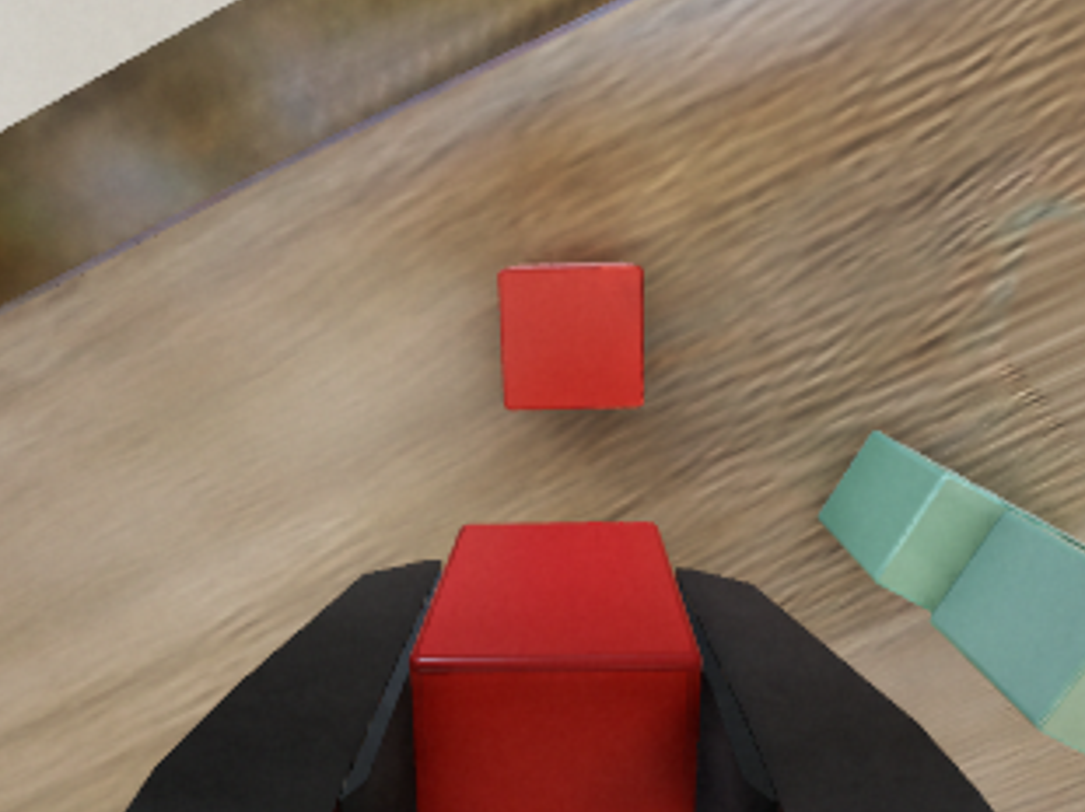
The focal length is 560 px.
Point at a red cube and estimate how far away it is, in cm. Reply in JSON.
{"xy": [614, 663], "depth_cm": 5.5}
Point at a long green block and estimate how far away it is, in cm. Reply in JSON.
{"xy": [918, 519], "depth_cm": 11.9}
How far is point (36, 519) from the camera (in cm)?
15.0
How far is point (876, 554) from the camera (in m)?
0.124
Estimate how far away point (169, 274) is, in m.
0.140
